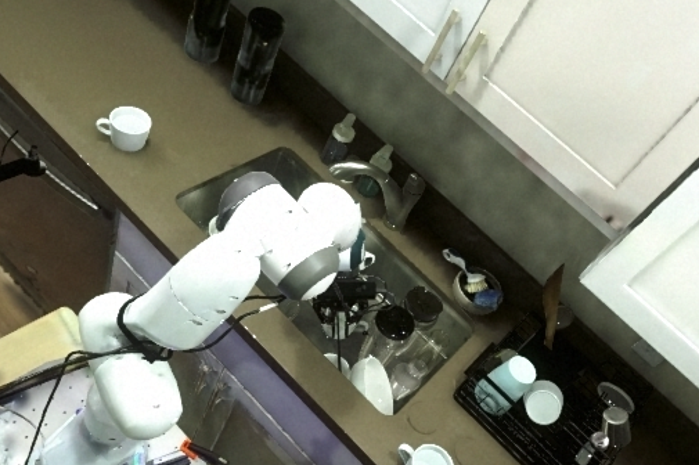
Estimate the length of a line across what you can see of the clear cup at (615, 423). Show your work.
True size ≈ 8.1 cm
Edge pixels: (615, 406), (615, 447)
Size in pixels = 447 - 406 = 41 px
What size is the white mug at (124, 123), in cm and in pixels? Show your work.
True size ≈ 10.1 cm
Edge pixels: (112, 111), (144, 143)
Size in pixels = √((144 - 112)² + (143 - 111)²) = 45 px
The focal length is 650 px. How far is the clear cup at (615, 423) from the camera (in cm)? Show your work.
Depth = focal length × true size / size in pixels = 650 × 8.1 / 41 = 128.4 cm
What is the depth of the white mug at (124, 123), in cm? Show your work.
Depth = focal length × true size / size in pixels = 650 × 10.1 / 45 = 145.9 cm
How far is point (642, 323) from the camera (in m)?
1.157
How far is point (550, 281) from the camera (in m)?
1.429
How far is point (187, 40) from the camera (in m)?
1.815
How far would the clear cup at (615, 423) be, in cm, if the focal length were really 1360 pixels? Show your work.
Depth = focal length × true size / size in pixels = 1360 × 8.1 / 41 = 268.7 cm
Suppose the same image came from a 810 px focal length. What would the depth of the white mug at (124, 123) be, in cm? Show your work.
Depth = focal length × true size / size in pixels = 810 × 10.1 / 45 = 181.8 cm
